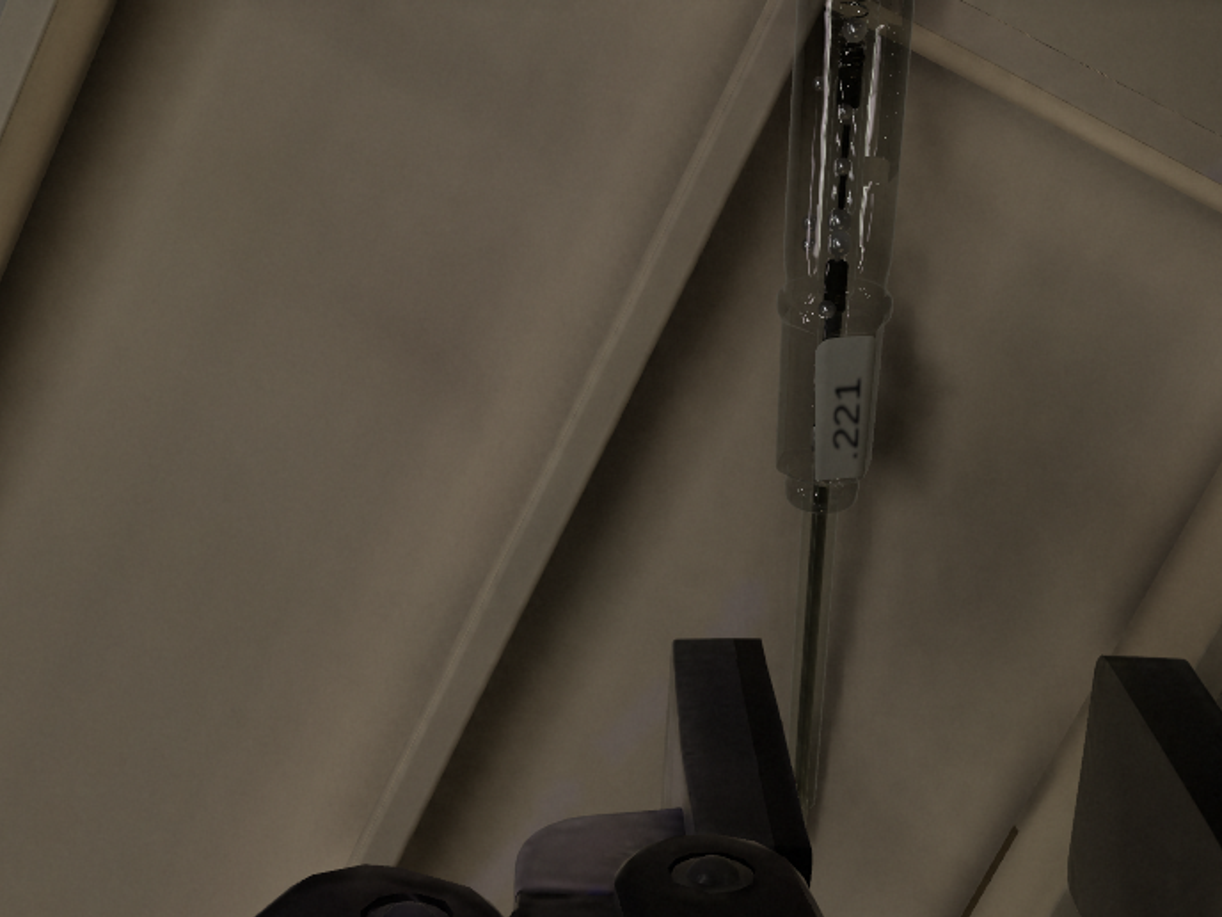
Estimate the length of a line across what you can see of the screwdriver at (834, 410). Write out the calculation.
Real span ≈ 1.3 cm
Endpoints: (778, 406), (875, 413)
Apparent span = √((875 - 778)² + (413 - 406)²) = 97 px
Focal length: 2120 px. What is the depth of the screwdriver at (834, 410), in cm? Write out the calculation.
Distance = focal length × real span / apparent span = 2120 × 1.3 / 97 = 28.4 cm
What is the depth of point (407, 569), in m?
0.31
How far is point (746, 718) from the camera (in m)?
0.15
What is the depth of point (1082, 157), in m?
0.30
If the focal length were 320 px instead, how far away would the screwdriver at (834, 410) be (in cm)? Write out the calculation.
Distance = focal length × real span / apparent span = 320 × 1.3 / 97 = 4.3 cm
